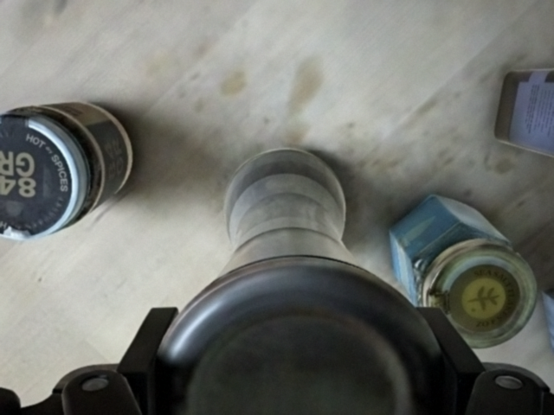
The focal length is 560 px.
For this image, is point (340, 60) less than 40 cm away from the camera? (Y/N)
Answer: Y.
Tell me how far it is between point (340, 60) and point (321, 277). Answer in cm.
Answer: 21 cm.
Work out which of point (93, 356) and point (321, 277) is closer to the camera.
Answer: Point (321, 277).
